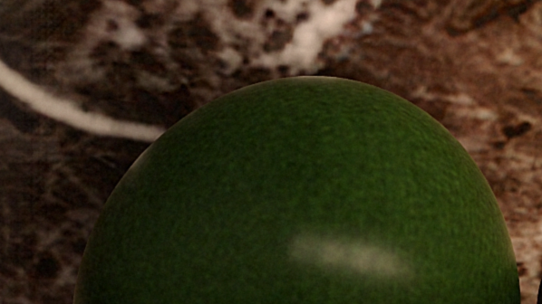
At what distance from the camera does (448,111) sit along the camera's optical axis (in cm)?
14.0

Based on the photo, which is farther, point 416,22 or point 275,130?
point 416,22

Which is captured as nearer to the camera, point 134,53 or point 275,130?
point 275,130

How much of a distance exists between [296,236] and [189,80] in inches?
2.49

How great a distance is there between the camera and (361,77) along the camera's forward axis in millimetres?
138

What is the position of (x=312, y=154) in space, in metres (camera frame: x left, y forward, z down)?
(-0.005, 0.087, 0.000)

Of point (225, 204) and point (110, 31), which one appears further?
point (110, 31)

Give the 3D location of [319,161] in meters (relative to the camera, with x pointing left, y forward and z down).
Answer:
(-0.006, 0.086, 0.001)

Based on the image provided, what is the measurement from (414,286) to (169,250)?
30 millimetres

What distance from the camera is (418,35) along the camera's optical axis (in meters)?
0.14

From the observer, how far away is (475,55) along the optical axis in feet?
0.45

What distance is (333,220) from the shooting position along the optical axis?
8.3 cm

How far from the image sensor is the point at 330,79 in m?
0.10

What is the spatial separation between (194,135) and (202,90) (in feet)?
0.14

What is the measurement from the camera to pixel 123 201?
0.10 meters

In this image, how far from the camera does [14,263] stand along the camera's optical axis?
147 mm

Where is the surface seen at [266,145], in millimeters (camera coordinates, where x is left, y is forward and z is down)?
(1, 88, -1)

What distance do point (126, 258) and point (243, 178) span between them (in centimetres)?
2.0

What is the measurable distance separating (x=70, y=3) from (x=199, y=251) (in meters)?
0.07

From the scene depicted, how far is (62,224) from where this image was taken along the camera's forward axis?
5.69 inches

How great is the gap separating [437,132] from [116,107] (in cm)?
6.8
